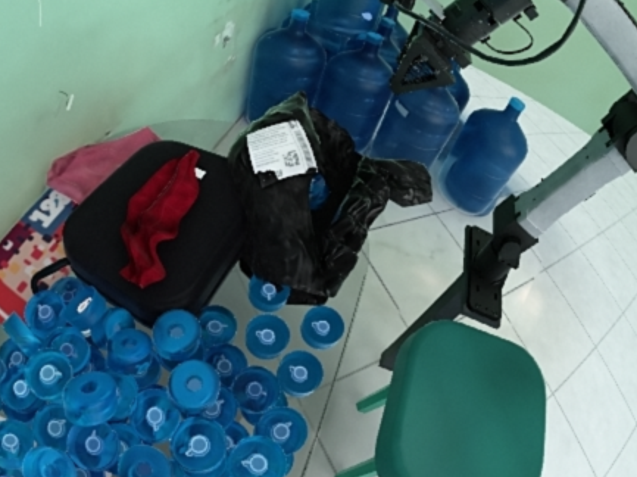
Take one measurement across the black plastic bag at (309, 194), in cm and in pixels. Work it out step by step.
True size ~ 24.8 cm
Endpoints: (244, 128), (361, 247)
Size in the image = sqrt((361 - 244)**2 + (247 - 128)**2) = 167 px
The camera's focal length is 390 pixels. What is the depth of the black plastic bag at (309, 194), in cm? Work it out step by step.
Distance from the camera = focal length * true size / size in the image = 390 * 24.8 / 167 = 57.9 cm
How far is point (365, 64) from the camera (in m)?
1.181
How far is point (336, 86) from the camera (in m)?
1.236
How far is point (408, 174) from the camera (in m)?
0.638
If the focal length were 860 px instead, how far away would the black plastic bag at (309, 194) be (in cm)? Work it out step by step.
Distance from the camera = focal length * true size / size in the image = 860 * 24.8 / 167 = 127.7 cm
